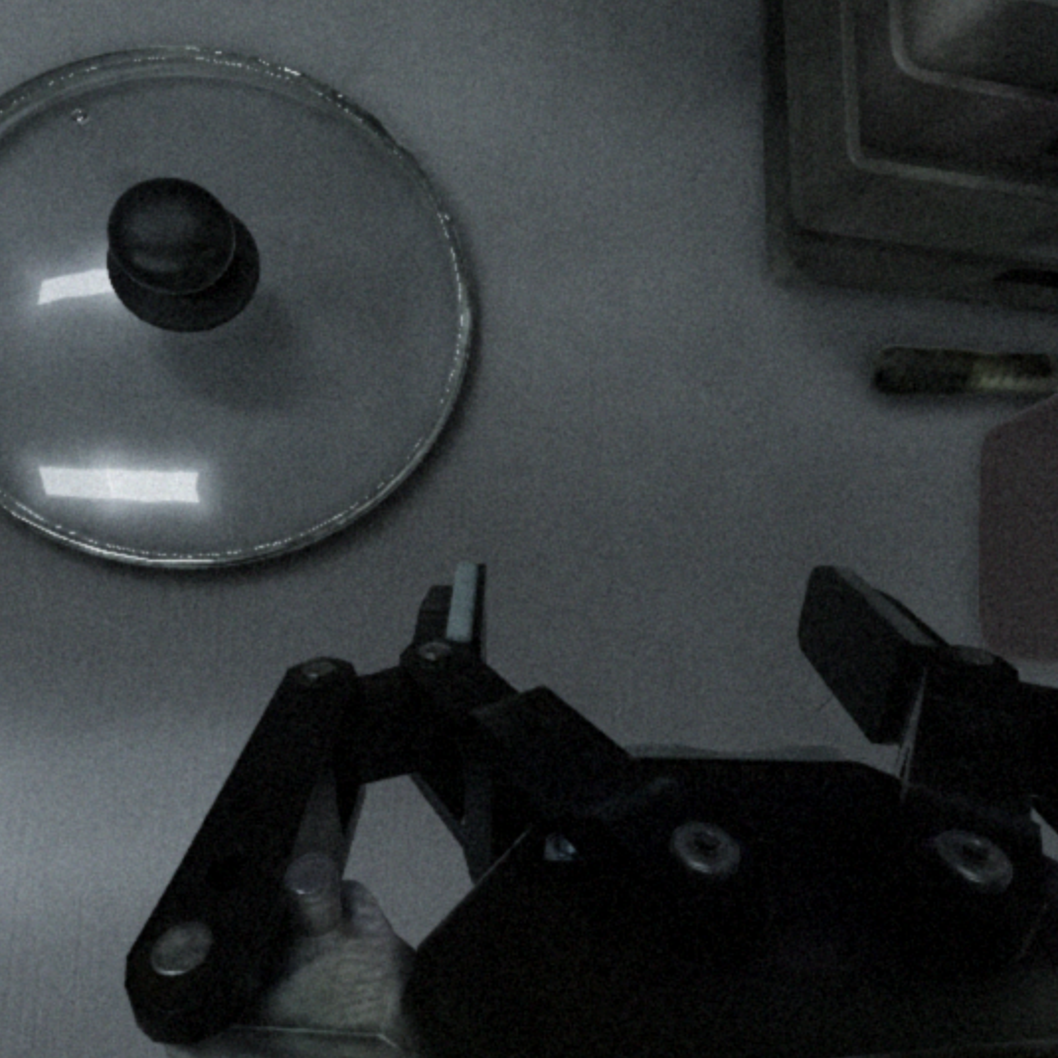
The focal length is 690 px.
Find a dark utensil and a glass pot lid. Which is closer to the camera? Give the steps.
Dark utensil: at (995, 378), depth ≈ 35.7 cm
Glass pot lid: at (103, 236), depth ≈ 28.1 cm
Depths: 28.1 < 35.7
Closer to the camera: glass pot lid
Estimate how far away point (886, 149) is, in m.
0.321
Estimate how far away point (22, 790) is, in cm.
27.6
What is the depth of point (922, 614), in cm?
34.8
